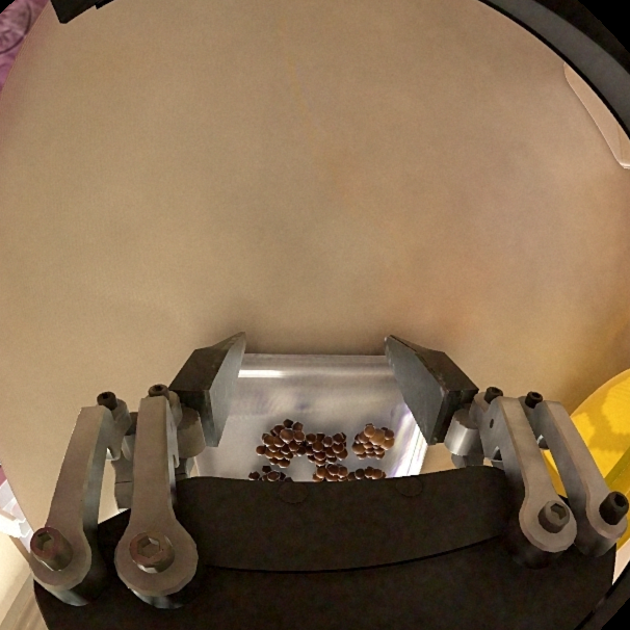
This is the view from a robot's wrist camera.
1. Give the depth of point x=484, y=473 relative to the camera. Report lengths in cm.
4
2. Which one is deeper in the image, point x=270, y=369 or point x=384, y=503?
point x=270, y=369
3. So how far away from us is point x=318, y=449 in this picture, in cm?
15
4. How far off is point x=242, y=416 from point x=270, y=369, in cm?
4
